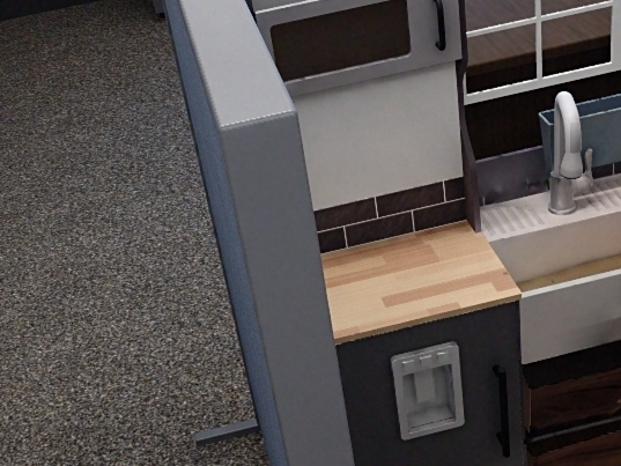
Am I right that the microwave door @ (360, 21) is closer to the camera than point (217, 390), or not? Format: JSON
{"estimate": true}
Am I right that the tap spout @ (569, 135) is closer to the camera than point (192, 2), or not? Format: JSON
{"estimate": false}
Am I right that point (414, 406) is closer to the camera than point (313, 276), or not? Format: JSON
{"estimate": false}
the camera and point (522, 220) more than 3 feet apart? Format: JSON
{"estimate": true}
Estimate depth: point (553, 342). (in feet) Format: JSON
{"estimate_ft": 6}
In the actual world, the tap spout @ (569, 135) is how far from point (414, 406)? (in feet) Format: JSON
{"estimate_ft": 2}
